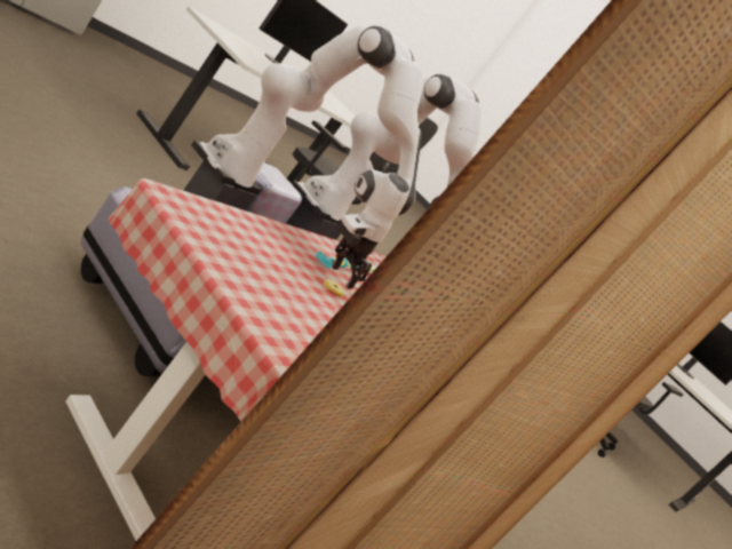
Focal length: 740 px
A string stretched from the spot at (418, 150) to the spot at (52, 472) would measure 1.3m.
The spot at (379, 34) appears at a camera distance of 2.0m.
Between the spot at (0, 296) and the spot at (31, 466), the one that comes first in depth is the spot at (31, 466).
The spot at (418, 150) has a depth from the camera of 2.1m.
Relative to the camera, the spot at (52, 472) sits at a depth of 1.9m.
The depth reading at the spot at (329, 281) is 2.1m.
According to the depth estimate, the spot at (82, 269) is 2.7m from the camera.
